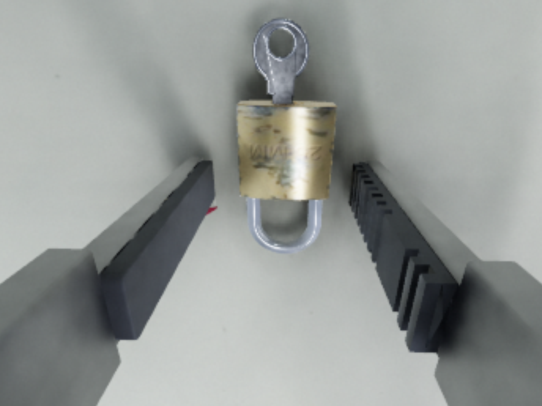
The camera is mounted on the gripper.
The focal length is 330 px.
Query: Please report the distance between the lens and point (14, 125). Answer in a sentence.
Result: Relative to the camera, point (14, 125) sits at a depth of 9.3 centimetres.
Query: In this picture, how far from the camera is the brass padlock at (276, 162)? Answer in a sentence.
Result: Measured from the camera, the brass padlock at (276, 162) is 8.0 centimetres away.
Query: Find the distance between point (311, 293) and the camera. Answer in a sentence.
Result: Point (311, 293) lies at roughly 11.0 centimetres from the camera.
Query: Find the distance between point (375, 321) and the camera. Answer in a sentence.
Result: Point (375, 321) lies at roughly 11.3 centimetres from the camera.
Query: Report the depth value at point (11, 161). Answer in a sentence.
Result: The photo places point (11, 161) at a depth of 9.7 centimetres.
